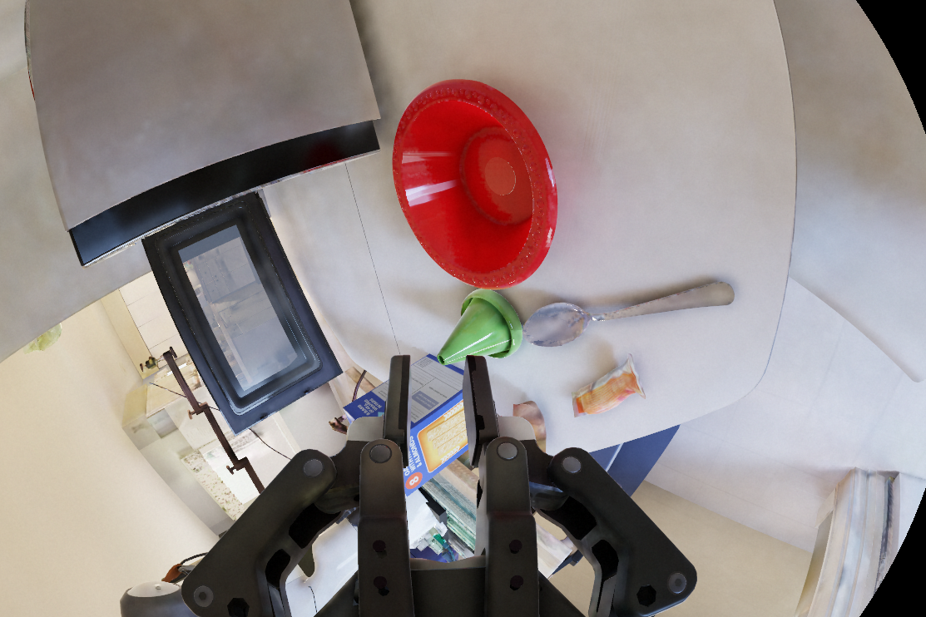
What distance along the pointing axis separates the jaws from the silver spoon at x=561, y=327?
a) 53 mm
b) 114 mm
b)
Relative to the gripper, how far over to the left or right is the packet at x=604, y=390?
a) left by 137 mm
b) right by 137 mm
b)
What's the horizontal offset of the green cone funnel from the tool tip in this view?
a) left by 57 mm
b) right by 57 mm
b)
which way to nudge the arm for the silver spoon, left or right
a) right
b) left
a)
